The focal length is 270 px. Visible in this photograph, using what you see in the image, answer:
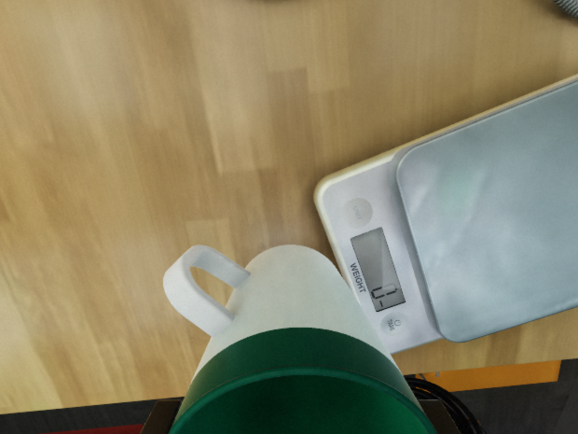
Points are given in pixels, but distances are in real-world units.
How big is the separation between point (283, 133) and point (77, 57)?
0.138m

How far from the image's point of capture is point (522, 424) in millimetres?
1197

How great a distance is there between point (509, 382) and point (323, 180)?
4.958ft

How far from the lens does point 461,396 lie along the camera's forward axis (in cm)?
115.2

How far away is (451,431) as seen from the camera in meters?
0.072

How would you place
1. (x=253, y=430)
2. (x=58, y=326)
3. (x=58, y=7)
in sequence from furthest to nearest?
1. (x=58, y=326)
2. (x=58, y=7)
3. (x=253, y=430)

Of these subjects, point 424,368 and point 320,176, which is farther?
point 424,368

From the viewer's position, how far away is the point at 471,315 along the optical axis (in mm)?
191

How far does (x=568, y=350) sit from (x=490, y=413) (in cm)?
138.0

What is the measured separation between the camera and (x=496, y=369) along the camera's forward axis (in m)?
1.118

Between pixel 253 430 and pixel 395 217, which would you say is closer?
pixel 253 430

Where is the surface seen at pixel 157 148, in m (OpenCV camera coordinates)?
(-0.092, -0.047, 0.185)

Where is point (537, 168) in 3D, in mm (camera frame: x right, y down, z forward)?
(150, -29, 166)

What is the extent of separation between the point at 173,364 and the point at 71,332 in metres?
0.090

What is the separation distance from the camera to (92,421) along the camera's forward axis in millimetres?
1161

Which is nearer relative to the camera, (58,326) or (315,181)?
(315,181)

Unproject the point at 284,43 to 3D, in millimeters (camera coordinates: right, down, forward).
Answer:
(-3, -108, 171)

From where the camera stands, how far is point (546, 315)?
7.56 inches

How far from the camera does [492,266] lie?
0.182 m

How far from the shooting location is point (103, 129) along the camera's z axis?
0.182 meters

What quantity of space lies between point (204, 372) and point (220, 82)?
168 mm

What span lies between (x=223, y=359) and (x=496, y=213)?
0.609ft

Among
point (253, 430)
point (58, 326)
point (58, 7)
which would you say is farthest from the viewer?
point (58, 326)
